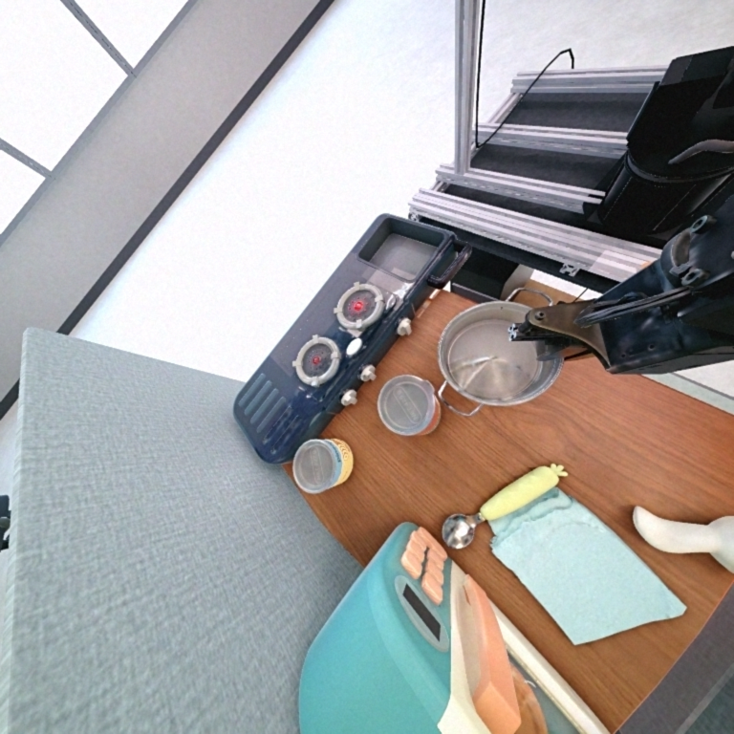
Query: The tomato can at [403, 415] less wide than 29 millimeters?
Result: No
Query: Compute the depth of the spoon at [511, 501] in camera coordinates.
Result: 236 millimeters
Query: Which of the two, the toy food at [723, 550] or the blue cloth at [586, 584], is further from the camera?
Result: The blue cloth
